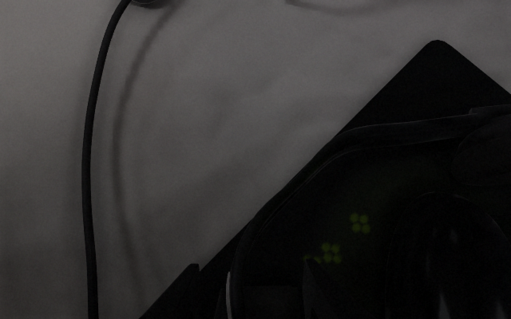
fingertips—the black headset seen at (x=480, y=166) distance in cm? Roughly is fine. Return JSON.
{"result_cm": 11}
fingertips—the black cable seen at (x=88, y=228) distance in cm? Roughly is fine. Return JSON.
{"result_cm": 8}
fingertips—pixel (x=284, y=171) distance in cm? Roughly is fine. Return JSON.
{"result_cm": 8}
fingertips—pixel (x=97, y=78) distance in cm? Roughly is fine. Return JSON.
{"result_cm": 13}
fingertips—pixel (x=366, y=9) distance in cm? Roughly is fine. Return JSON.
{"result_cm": 18}
